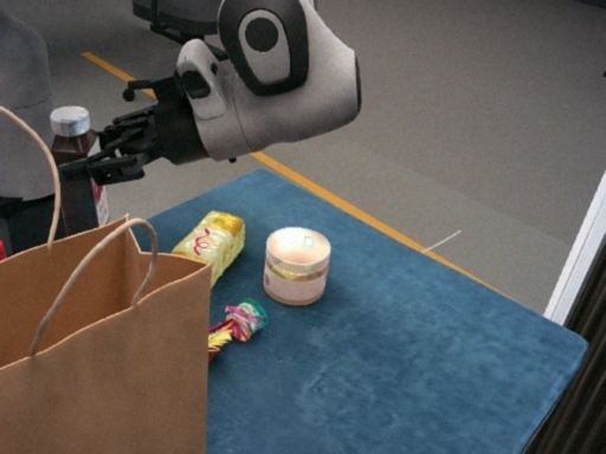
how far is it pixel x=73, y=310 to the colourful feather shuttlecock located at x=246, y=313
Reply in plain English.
Estimated: 25.7 centimetres.

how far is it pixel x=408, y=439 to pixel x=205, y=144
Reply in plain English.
Estimated: 38.3 centimetres.

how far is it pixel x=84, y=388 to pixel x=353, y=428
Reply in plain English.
Estimated: 34.1 centimetres.

